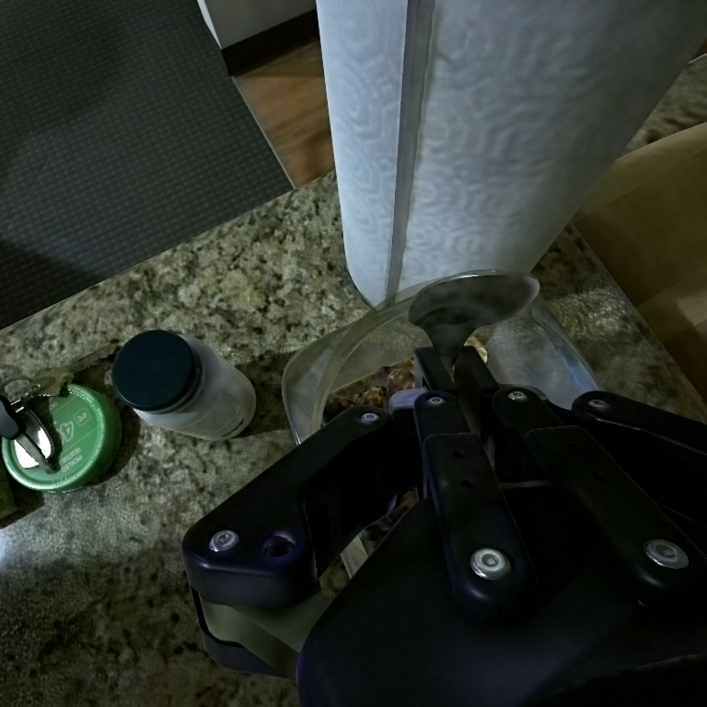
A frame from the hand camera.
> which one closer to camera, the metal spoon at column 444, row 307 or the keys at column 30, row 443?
The metal spoon
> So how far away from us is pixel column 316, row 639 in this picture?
2.7 inches
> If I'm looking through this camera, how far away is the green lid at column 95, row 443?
12.2 inches
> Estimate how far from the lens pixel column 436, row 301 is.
5.5 inches
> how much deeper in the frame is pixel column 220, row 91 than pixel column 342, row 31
56.8 inches
